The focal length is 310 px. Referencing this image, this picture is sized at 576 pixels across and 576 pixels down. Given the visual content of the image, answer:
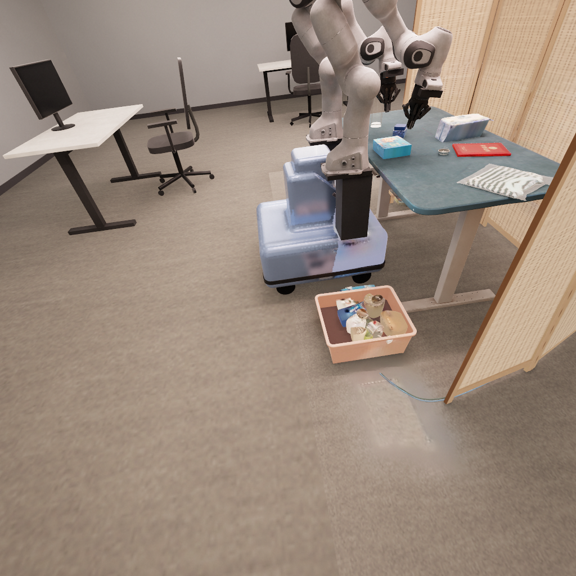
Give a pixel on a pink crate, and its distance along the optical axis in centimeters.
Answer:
(383, 345), 145.0 centimeters

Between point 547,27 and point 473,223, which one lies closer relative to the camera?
point 473,223

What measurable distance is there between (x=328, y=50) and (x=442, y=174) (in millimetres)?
675

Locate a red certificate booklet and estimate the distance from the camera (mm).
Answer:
(469, 149), 1467 mm

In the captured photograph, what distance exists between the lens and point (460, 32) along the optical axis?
1930 millimetres

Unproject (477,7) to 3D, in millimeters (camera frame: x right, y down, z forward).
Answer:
(1152, -1701, 1854)

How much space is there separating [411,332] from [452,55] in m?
1.892

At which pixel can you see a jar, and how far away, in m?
(375, 307), 1.532 m

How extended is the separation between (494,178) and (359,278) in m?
0.872

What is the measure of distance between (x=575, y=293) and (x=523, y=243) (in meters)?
0.626

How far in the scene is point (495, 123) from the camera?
2020 mm

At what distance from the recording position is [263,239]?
5.681 feet

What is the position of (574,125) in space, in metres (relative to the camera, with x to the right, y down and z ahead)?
(1.424, -0.806, 1.518)

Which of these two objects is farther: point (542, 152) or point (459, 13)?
point (459, 13)

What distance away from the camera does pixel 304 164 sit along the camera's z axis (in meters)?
1.547

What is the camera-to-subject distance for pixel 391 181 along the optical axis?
1.319 m

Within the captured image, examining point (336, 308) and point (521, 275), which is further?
point (336, 308)

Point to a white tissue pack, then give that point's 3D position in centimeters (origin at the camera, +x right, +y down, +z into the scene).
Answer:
(448, 125), at (81.2, -82.3, 155.0)

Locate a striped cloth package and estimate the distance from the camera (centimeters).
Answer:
(507, 186), 115.2 centimeters

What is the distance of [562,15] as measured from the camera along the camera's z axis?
150.0 cm

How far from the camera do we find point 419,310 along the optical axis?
1.717 metres

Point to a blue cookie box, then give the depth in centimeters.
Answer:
[383, 146], 149.9 centimeters

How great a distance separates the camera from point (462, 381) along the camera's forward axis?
1.238 metres
